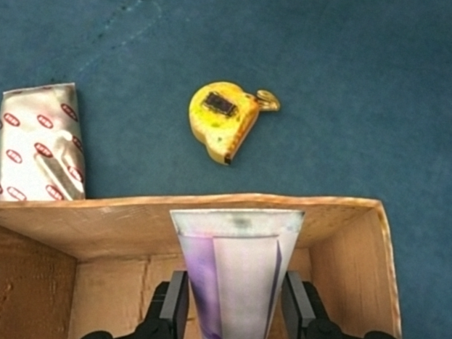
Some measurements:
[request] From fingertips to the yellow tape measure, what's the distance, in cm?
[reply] 22 cm
